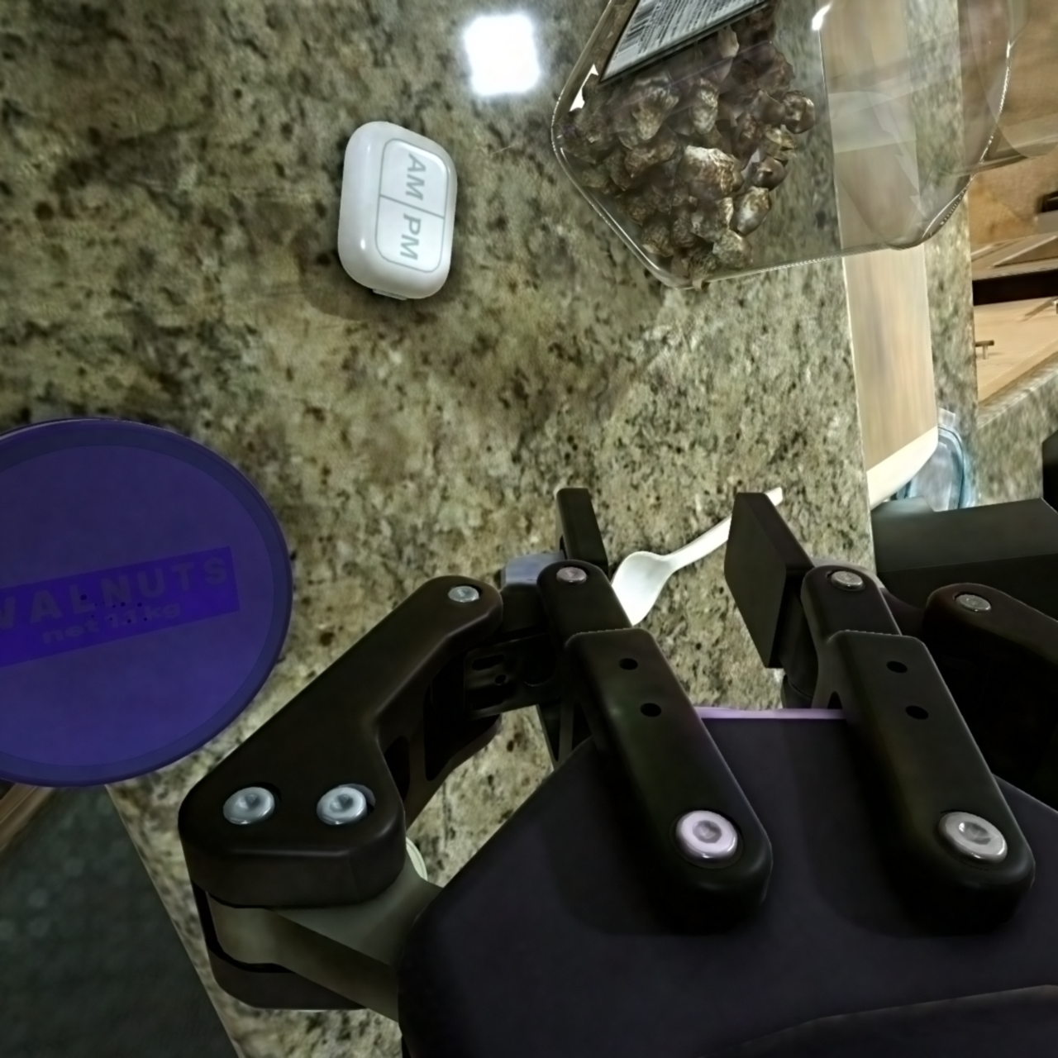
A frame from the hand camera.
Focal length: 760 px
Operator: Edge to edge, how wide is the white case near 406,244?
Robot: 44 mm.
